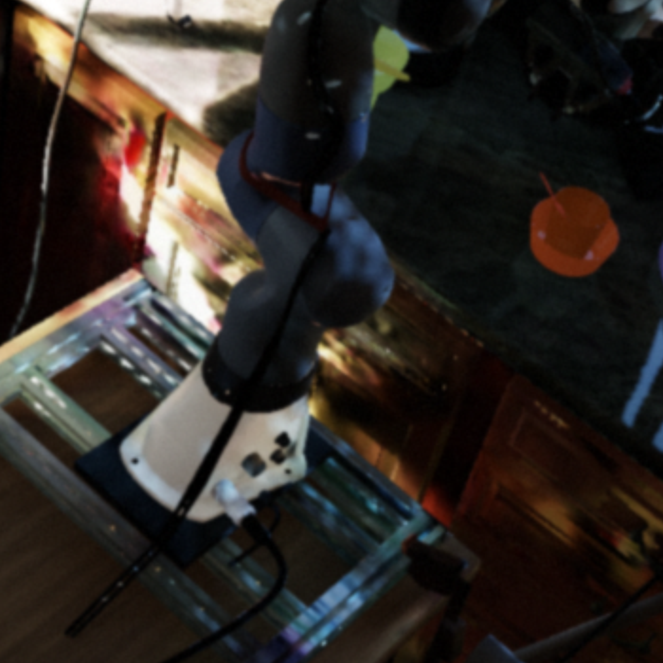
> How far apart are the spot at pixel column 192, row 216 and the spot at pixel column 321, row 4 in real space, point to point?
1.0 meters
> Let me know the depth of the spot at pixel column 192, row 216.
2.4 meters
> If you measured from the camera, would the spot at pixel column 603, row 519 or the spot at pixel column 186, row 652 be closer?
The spot at pixel column 186, row 652
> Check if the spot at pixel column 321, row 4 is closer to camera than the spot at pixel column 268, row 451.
Yep
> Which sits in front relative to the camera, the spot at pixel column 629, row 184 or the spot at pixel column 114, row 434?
The spot at pixel column 114, row 434
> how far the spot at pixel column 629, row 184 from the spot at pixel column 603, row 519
0.5 meters
